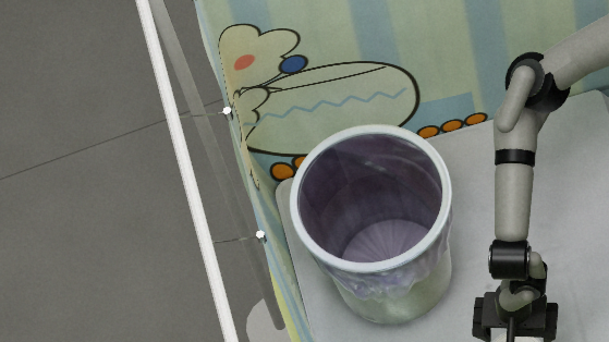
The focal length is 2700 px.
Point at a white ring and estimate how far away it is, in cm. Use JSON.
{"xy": [326, 258], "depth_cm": 435.7}
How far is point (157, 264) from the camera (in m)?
5.56
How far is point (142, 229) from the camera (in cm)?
560.0
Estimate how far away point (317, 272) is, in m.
4.68
